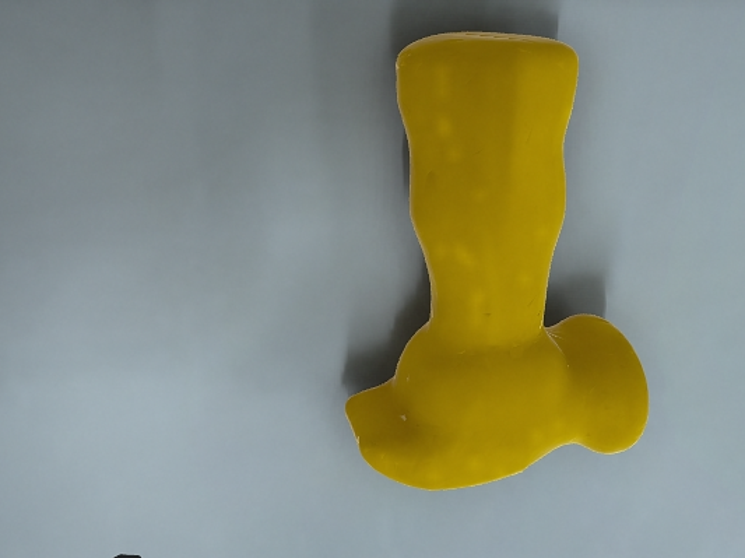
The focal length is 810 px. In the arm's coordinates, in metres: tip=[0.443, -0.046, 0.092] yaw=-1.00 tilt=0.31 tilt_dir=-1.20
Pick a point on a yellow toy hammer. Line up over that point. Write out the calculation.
Yellow toy hammer: pixel (555, 393)
Spot straight below the gripper: (264, 247)
Offset right in the picture ≈ 0.065 m
Offset up in the picture ≈ -0.029 m
Picture right, in the arm's axes = (cos(yaw), sin(yaw)) = (cos(-1.00), sin(-1.00)) = (0.540, -0.841)
Picture up, in the arm's axes = (-sin(yaw), cos(yaw)) = (0.841, 0.540)
Move = offset right · picture right + offset up · picture up = 0.065 · (0.540, -0.841) + (-0.029) · (0.841, 0.540) = (0.011, -0.070) m
Goal = tip + move = (0.443, -0.046) + (0.011, -0.070) = (0.454, -0.116) m
Length of the move = √(0.011² + (-0.070)²) = 0.071 m
Already lined up (within 0.02 m)? 0.071 ≥ 0.02, so no
